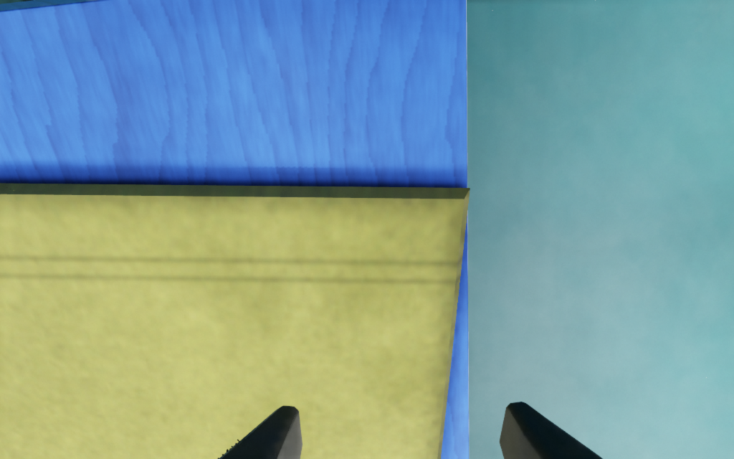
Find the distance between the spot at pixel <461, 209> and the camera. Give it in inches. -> Its depth is about 3.6 in.
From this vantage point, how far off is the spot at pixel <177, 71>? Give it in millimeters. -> Roughly 86 mm from the viewpoint.
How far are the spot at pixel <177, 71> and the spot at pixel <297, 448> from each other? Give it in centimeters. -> About 6.9 cm.
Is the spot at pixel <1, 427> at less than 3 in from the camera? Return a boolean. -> False
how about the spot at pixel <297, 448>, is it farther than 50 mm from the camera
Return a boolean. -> True
